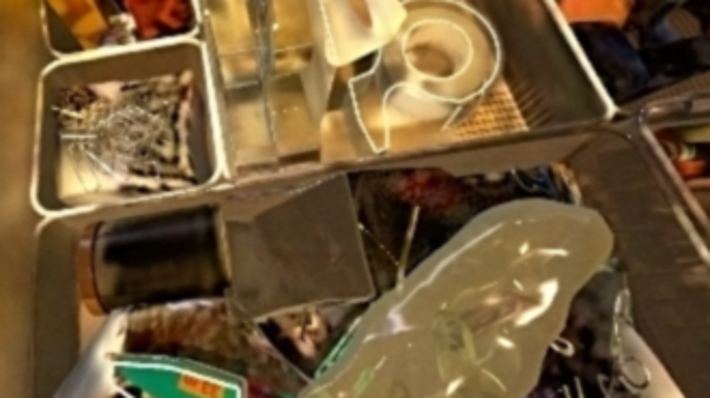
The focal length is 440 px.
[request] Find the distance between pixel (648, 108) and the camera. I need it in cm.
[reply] ~19.9 centimetres
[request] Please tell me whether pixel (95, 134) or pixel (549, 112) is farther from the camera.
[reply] pixel (549, 112)
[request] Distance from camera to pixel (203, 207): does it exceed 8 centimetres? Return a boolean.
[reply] true
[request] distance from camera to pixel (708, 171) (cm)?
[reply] ~21.8 centimetres
